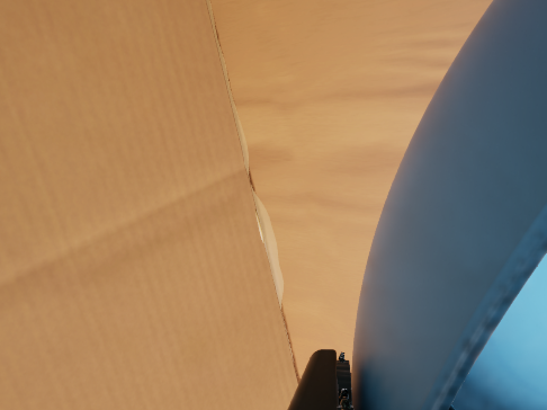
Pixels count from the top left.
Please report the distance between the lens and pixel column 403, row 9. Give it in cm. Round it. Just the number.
31
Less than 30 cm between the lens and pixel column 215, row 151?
no
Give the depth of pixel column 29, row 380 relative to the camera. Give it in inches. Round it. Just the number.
13
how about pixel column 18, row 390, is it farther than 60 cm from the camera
no
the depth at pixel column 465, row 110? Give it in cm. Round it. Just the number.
6
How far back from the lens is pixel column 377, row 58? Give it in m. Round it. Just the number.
0.33
